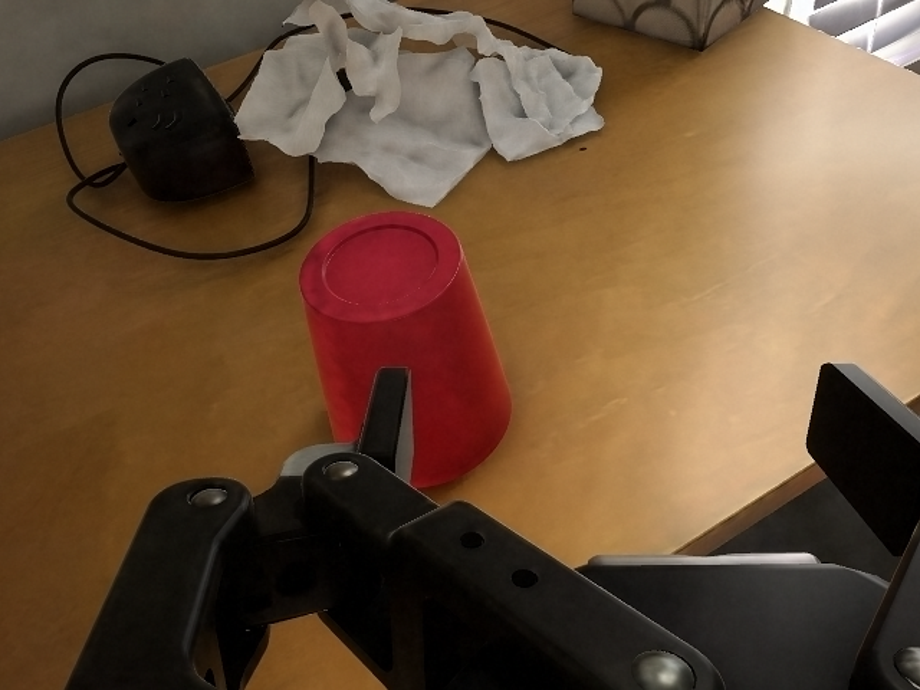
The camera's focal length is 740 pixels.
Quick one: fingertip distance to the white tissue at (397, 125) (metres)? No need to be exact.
0.31 m.
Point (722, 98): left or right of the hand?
It's right for point (722, 98).
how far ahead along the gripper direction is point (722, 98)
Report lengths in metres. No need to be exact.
About 0.31 m, forward only.
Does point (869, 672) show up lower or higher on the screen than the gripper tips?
Point (869, 672) is lower in the shot.
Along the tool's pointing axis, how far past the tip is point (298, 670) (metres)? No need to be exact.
I'd say 0.03 m.
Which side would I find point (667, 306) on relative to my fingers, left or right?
Hmm, right.
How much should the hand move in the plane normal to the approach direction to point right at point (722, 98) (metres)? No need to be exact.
Move 0.12 m to the right and 0.04 m up.
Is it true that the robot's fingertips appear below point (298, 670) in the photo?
No.
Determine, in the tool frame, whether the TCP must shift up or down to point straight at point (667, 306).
You'd move down.
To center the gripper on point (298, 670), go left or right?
Point (298, 670)? left.
